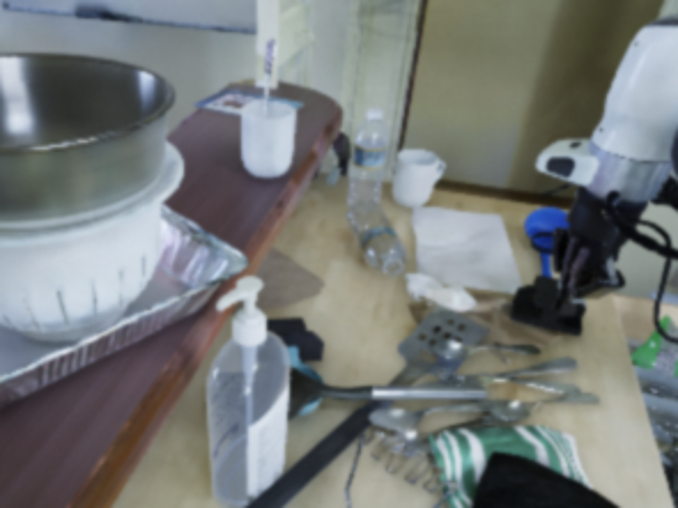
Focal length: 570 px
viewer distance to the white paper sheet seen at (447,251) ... 1071 millimeters.
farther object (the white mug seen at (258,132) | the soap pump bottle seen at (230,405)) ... The white mug.
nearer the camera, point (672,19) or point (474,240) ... Point (672,19).
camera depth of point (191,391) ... 714 millimeters.
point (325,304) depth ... 904 millimeters.
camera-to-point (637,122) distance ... 633 millimeters.
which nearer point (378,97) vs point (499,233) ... Point (499,233).
